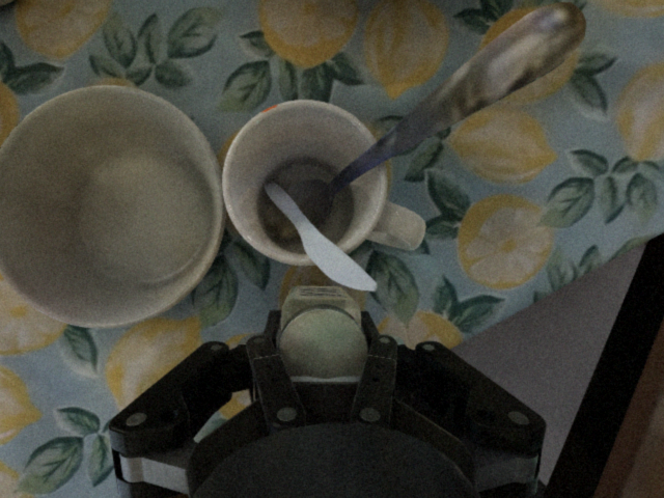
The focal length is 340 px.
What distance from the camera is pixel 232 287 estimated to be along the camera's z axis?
0.257 m

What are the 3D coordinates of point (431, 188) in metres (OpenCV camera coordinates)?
(0.078, -0.048, 0.274)

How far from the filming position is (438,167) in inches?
10.77

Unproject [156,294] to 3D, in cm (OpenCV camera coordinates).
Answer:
(-12.5, 3.2, 23.1)

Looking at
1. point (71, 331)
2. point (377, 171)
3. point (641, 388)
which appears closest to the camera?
point (377, 171)

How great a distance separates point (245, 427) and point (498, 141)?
27.7 centimetres

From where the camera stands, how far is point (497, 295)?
27.8 centimetres

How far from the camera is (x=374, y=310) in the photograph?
0.269 meters

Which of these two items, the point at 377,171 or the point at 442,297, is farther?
the point at 442,297

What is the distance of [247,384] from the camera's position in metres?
0.151

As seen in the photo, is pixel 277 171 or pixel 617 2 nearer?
pixel 277 171

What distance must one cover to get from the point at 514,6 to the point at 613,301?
1.132 meters

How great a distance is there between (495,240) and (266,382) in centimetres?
22.8

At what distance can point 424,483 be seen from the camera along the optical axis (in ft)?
0.205

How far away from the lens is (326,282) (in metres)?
0.265

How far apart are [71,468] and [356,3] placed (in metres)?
0.425

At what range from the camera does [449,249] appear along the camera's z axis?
0.902ft
